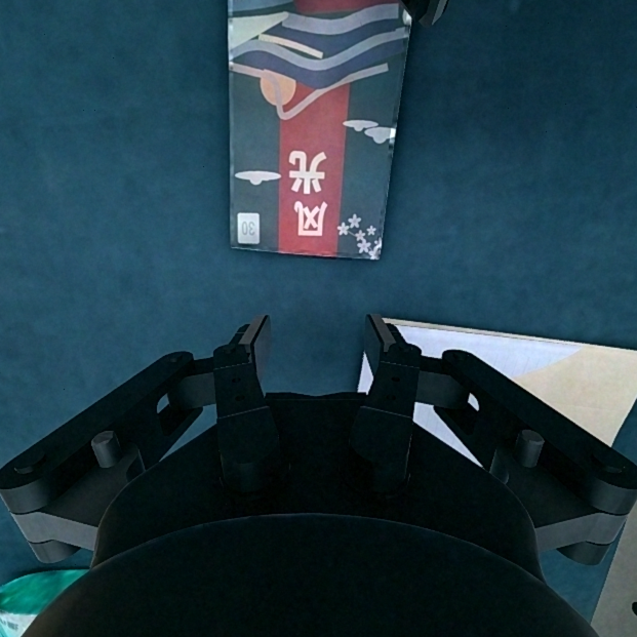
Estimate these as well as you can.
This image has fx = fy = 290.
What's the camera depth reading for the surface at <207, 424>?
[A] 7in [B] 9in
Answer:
B
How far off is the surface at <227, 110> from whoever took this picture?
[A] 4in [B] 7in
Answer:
B
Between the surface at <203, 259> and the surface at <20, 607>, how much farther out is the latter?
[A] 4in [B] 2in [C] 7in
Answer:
B
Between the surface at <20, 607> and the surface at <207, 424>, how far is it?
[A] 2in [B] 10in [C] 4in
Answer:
B
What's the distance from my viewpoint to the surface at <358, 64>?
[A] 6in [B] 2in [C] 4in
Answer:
A
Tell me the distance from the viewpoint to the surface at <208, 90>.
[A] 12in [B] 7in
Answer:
B
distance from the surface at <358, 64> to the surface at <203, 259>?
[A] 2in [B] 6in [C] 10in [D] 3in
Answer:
B
